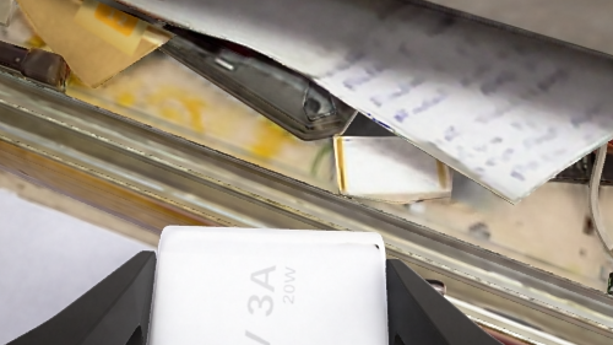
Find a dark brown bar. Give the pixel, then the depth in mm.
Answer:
(44, 71), 173 mm

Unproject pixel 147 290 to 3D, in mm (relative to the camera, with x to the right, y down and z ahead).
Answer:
(-30, 22, 104)

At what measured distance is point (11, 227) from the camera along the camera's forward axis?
184mm

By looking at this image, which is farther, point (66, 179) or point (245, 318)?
point (66, 179)

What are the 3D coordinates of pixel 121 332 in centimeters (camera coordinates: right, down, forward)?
(-3.0, 2.5, 8.8)

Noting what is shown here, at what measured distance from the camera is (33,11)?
18.9cm

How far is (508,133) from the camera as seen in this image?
0.151 meters

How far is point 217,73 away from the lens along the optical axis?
0.580 ft

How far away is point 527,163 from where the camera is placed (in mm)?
151

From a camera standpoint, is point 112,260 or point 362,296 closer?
point 362,296

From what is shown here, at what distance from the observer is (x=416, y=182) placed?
0.583ft

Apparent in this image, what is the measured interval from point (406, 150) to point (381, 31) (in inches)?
1.67

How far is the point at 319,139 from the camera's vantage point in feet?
0.593

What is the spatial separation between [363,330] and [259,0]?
9.8 cm

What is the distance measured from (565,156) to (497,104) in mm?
22

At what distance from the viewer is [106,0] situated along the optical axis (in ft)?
0.592

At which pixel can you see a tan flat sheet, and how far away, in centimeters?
(69, 16), 18.4 centimeters
